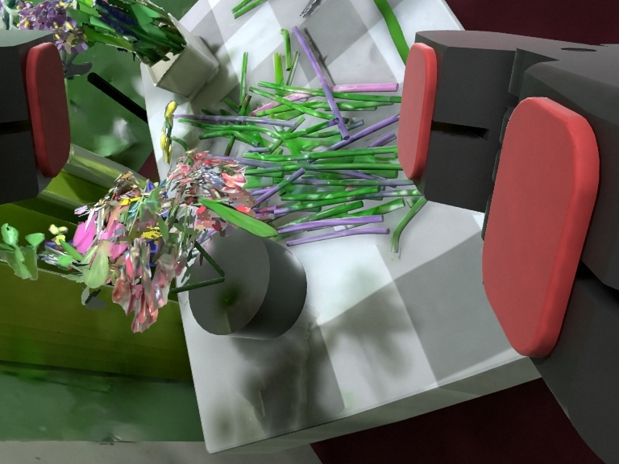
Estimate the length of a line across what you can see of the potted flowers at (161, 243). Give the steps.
Physical size ≈ 16.3 cm
Opposite edges: (121, 173), (212, 334)
Size in pixels = √((212 - 121)² + (334 - 173)²) = 185 px
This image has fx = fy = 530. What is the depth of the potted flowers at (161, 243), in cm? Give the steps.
Depth = focal length × physical size / size in pixels = 530 × 16.3 / 185 = 46.7 cm
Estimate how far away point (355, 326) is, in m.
0.446
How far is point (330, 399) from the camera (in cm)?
44.1
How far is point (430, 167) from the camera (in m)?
0.132
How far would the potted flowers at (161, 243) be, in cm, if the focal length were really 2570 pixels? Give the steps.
Depth = focal length × physical size / size in pixels = 2570 × 16.3 / 185 = 226.4 cm
